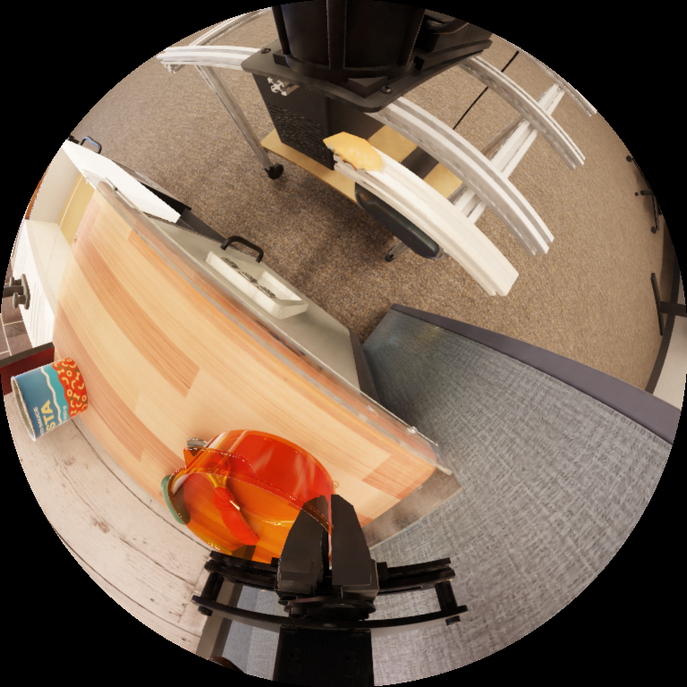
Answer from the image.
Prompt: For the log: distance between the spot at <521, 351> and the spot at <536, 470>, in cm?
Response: 10.7

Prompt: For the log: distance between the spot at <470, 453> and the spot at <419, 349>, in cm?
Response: 21.6

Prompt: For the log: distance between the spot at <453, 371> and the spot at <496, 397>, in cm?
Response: 8.0

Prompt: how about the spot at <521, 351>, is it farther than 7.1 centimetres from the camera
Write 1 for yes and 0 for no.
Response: 1

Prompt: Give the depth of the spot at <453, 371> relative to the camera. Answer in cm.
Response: 25.3

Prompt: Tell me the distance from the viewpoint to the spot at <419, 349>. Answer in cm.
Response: 36.1

